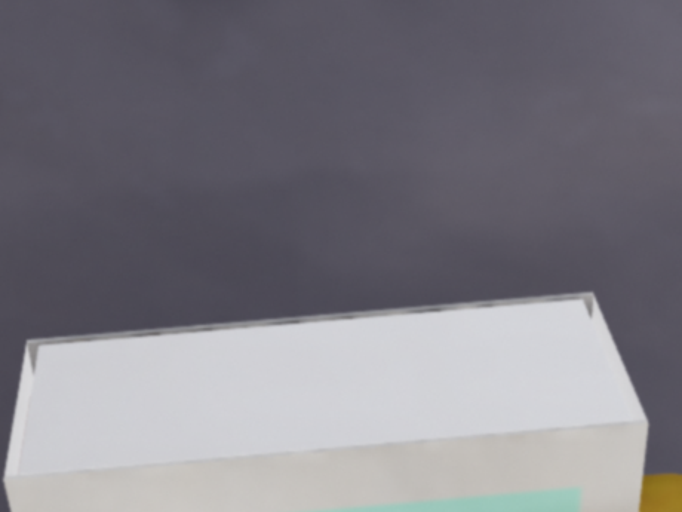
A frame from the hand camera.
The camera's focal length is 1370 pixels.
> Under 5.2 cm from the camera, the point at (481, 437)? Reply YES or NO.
NO
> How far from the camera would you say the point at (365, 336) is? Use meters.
0.085
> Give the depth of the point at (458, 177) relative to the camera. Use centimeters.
12.6
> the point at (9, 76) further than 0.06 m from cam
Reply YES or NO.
YES
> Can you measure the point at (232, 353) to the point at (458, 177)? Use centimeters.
4.7
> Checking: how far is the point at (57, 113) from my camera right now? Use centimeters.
12.1
